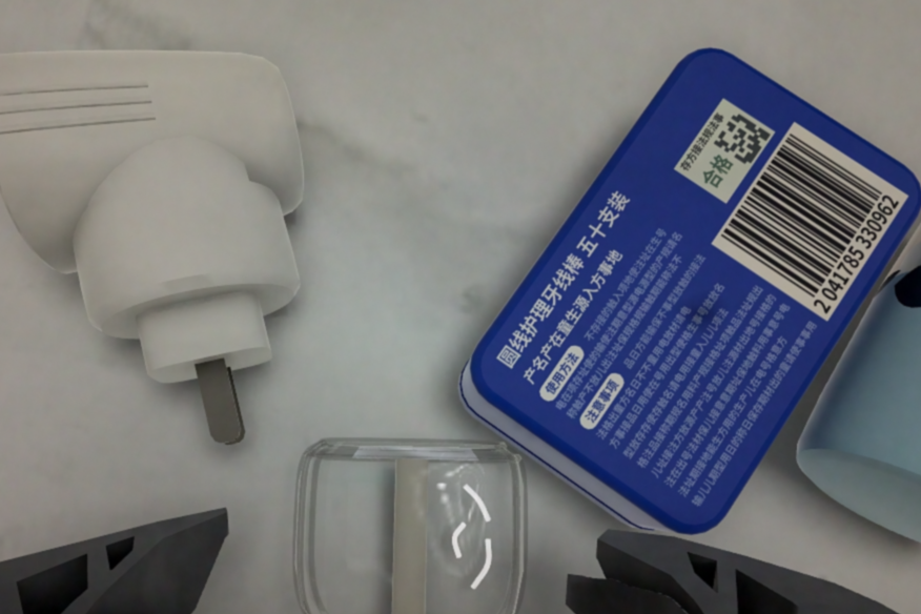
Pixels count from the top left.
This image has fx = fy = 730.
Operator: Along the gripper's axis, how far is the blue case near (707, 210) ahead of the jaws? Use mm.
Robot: 38
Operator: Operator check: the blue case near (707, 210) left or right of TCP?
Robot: right
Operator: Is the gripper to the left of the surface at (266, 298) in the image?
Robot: No.
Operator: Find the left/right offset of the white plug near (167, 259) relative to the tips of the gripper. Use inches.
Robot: 1.6 to the left
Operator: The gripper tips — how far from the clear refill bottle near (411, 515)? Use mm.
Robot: 18
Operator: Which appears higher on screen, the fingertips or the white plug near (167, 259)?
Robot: The white plug near (167, 259).
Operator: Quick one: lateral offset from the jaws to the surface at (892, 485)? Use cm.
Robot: 8.9 to the right
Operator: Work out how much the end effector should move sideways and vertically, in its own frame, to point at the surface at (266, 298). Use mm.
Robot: 29 to the left; 37 up
